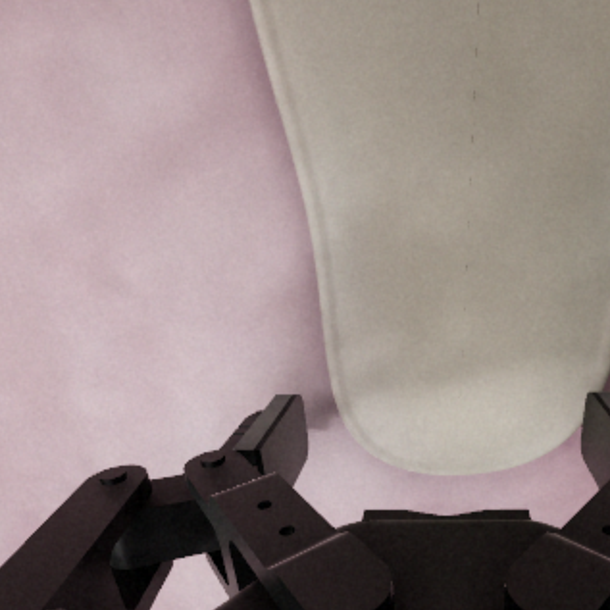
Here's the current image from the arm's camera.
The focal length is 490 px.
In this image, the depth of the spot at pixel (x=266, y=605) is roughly 2.6 inches.
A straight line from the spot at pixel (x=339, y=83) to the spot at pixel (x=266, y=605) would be 4.4 inches long.
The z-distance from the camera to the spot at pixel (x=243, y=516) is 3.1 inches.
